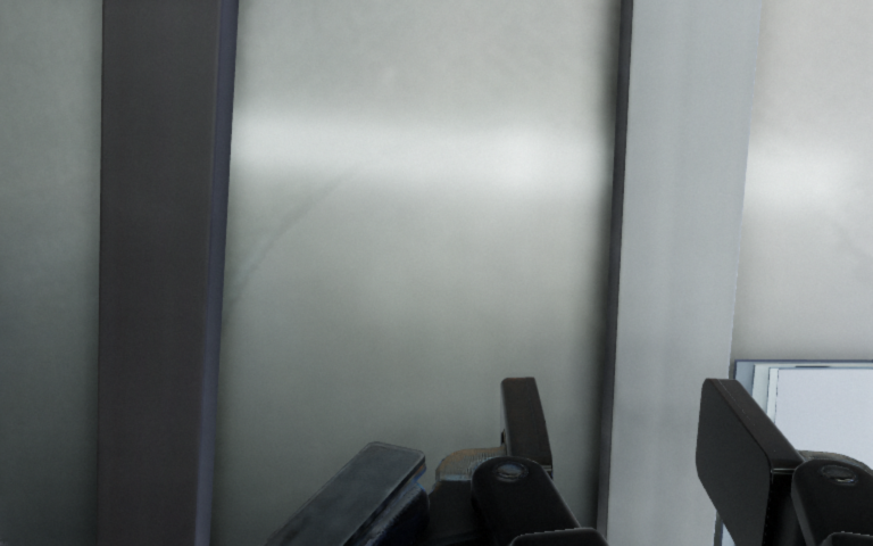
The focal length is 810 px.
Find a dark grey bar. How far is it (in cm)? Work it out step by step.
Location: (159, 60)
Opposite edges: (99, 271), (223, 274)
Size in pixels = √((223 − 99)² + (274 − 271)²) = 124 px
Actual size ≈ 2.8 cm
Depth = focal length × actual size ÷ size in pixels = 810 × 2.8 ÷ 124 = 18.3 cm
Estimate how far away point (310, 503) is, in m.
0.106
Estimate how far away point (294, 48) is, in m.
0.185
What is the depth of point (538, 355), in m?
0.203
